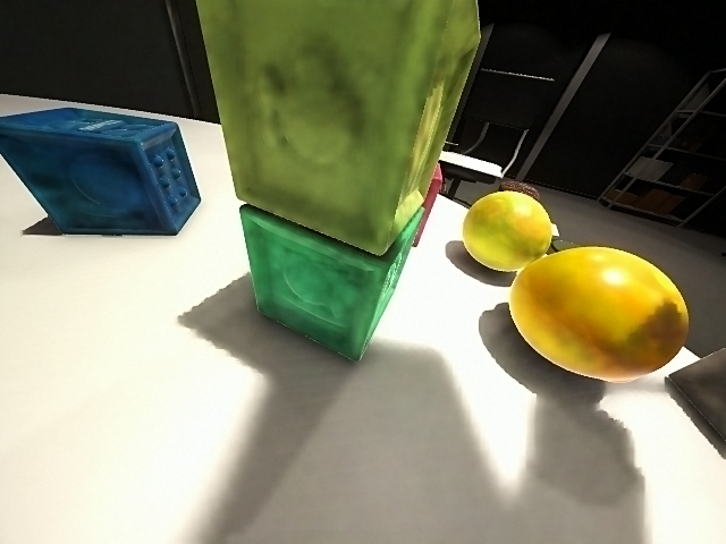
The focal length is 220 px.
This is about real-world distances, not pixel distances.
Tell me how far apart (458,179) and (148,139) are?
1.71 m

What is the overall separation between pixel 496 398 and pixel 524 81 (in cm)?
198.5

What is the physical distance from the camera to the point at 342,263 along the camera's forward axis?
2.80 inches

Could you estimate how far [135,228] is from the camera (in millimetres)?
132

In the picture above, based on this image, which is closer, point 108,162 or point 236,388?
point 236,388

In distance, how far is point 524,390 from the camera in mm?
97

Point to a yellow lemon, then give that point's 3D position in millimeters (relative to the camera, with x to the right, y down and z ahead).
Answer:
(509, 244), at (93, -18, 139)

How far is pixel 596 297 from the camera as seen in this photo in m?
0.08

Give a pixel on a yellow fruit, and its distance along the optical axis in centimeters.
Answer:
(590, 334), 8.1 centimeters

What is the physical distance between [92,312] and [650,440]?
0.23m

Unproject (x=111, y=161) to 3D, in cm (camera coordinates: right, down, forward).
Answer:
(-12.7, -5.6, 11.1)

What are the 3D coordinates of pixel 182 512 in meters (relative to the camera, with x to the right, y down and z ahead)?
(-0.046, 0.061, 0.056)

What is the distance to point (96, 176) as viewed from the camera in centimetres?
11.2

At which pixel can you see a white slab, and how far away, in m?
[496,175], 1.285 m

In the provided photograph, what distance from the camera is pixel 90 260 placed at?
11.3 centimetres

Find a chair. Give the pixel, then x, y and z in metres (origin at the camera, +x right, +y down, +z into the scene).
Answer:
(516, 96), at (0.975, -1.111, 1.398)

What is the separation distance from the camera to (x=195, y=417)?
0.233 ft

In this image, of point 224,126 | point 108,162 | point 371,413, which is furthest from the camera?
point 108,162

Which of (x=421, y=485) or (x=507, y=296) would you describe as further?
(x=507, y=296)

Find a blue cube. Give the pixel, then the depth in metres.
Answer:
[81, 169], 0.109 metres

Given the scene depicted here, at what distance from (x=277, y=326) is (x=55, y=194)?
137mm

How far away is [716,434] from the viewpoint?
96 millimetres
